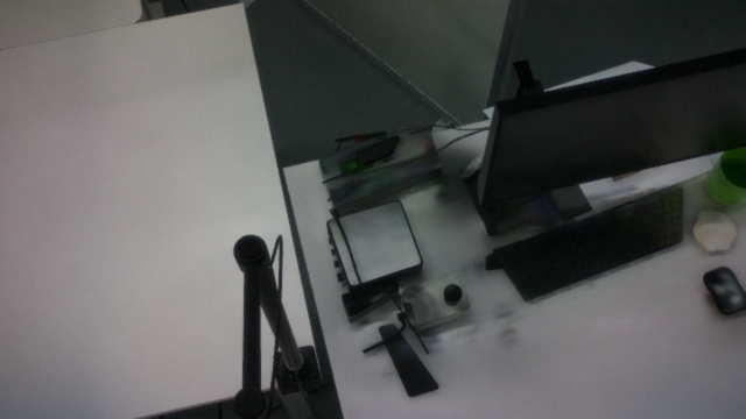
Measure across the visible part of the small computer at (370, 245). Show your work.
Physical span ~ 15.8 cm
Endpoints: (332, 254), (413, 235)
Span in pixels = sqrt((413 - 332)**2 + (254 - 235)**2) = 83 px
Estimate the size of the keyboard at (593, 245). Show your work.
Physical span ~ 36.5 cm
Endpoints: (507, 276), (682, 215)
Span in pixels = sqrt((682 - 507)**2 + (276 - 215)**2) = 185 px
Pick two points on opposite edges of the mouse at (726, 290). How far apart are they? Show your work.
Physical span ~ 9.2 cm
Endpoints: (714, 269), (738, 312)
Span in pixels = sqrt((738 - 714)**2 + (312 - 269)**2) = 49 px
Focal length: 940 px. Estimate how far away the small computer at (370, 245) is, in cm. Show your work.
Depth = focal length * physical span / span in pixels = 940 * 15.8 / 83 = 178.9 cm
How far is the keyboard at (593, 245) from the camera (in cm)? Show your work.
Depth = focal length * physical span / span in pixels = 940 * 36.5 / 185 = 185.5 cm
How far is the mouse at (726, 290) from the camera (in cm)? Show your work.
Depth = focal length * physical span / span in pixels = 940 * 9.2 / 49 = 176.5 cm
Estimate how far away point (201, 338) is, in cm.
171.4
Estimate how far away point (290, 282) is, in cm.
175.1
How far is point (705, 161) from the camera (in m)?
1.87
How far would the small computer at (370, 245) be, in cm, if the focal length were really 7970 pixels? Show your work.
Depth = focal length * physical span / span in pixels = 7970 * 15.8 / 83 = 1517.2 cm
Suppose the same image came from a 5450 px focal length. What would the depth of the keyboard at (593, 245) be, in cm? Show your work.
Depth = focal length * physical span / span in pixels = 5450 * 36.5 / 185 = 1075.3 cm
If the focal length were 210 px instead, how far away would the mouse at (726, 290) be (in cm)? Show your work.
Depth = focal length * physical span / span in pixels = 210 * 9.2 / 49 = 39.4 cm
